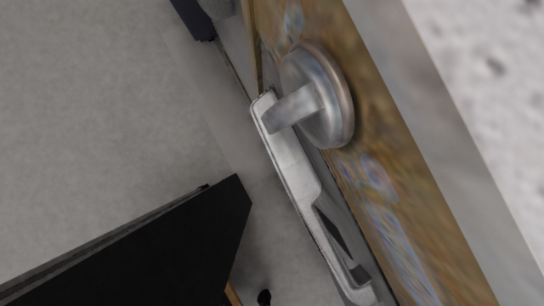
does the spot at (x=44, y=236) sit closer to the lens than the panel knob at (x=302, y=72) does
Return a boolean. false
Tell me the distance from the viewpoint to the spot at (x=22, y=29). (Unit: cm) roughly 62.4 cm
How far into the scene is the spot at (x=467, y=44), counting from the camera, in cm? roughly 2.9 cm
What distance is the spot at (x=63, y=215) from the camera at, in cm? roughly 62.2 cm
